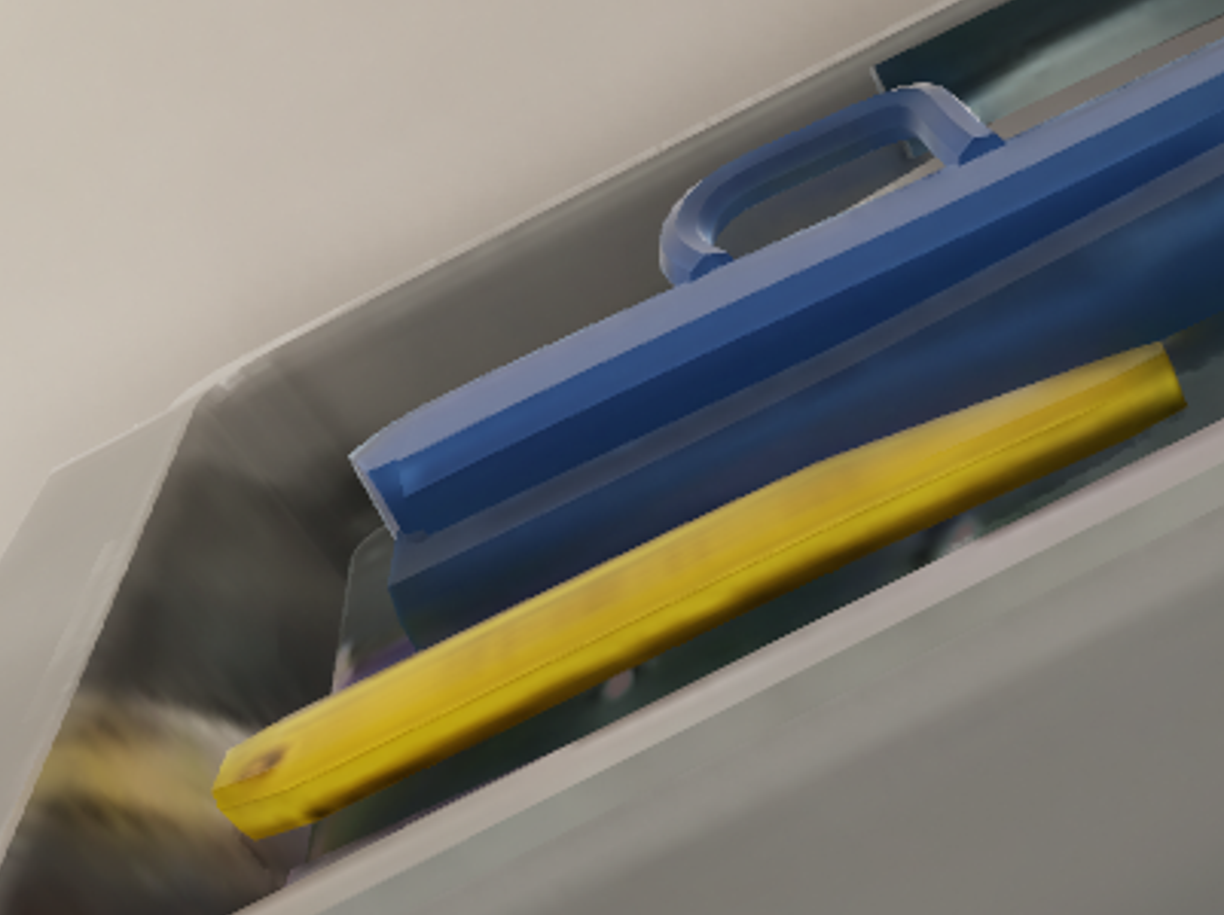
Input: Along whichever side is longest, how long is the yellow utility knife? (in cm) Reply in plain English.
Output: I make the yellow utility knife about 7.8 cm.
